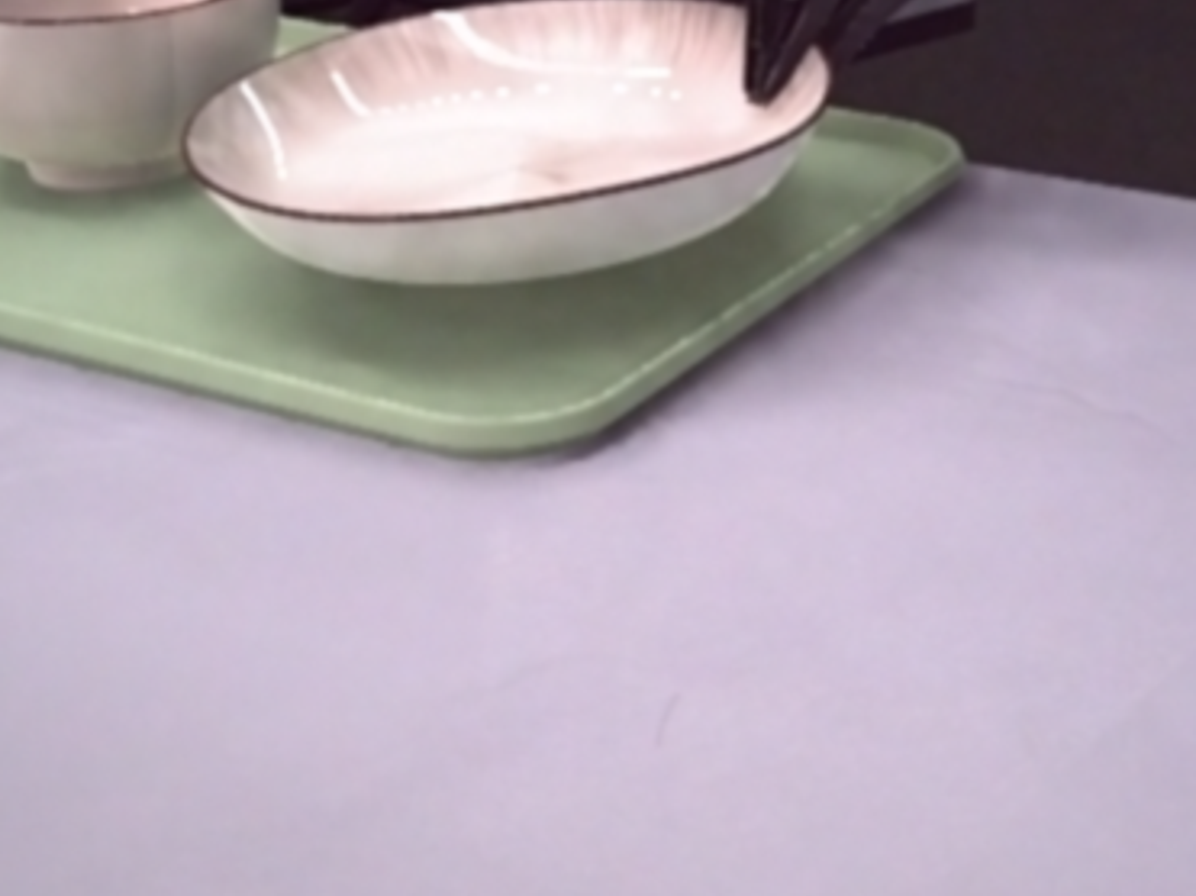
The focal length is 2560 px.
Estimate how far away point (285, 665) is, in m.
0.538
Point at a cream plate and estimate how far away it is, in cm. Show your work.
Pixel: (585, 165)
Opposite edges: (197, 180), (828, 101)
Apparent span = √((828 - 197)² + (180 - 101)²) = 636 px
Actual span ≈ 17.4 cm
Depth = focal length · actual span / apparent span = 2560 · 17.4 / 636 = 70.0 cm
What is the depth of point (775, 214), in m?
0.776
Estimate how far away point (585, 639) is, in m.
0.546
